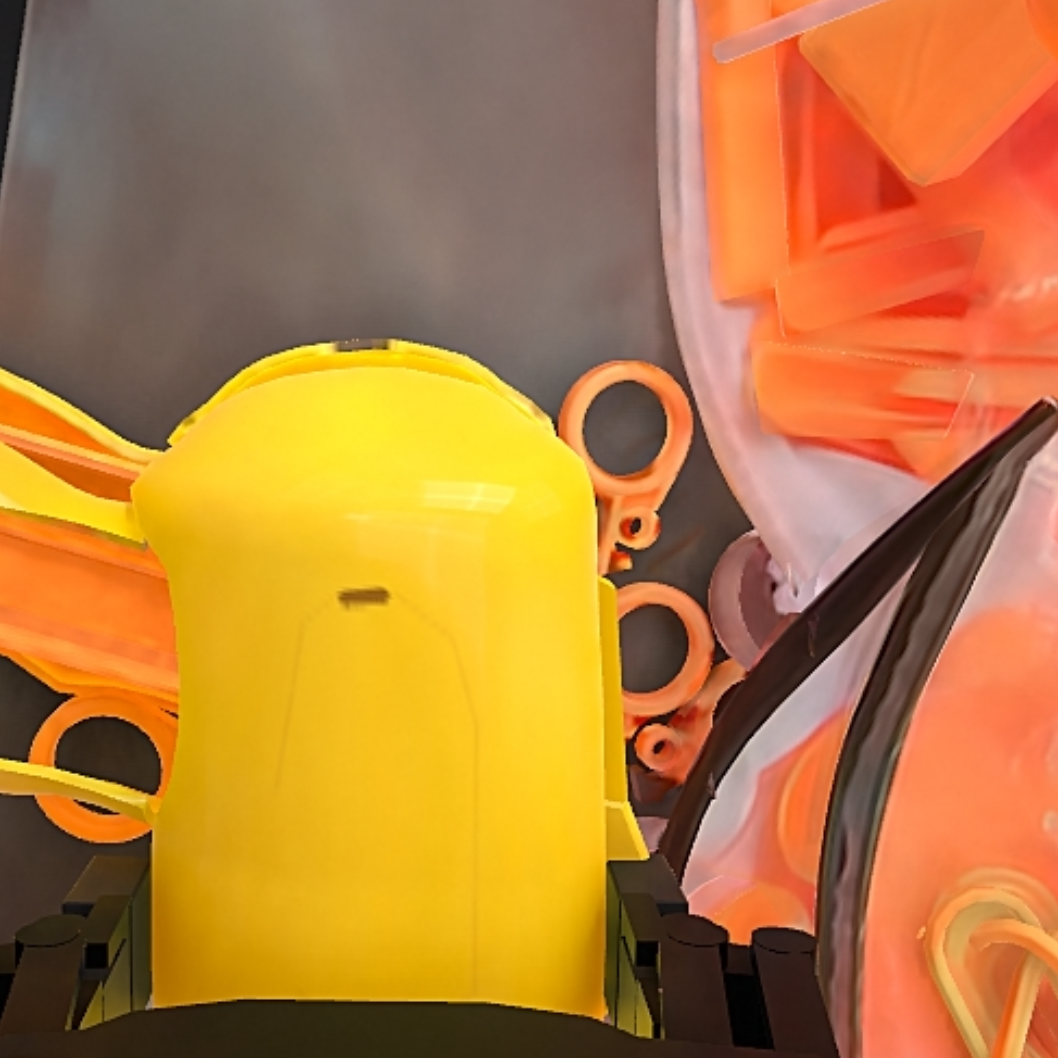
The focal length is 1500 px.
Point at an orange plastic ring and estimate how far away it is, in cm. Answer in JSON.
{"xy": [633, 487], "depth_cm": 26.5}
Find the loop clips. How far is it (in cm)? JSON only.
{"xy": [1026, 1026], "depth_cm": 21.7}
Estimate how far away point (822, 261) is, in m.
0.258
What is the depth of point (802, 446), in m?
0.262
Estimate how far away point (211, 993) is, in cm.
18.2
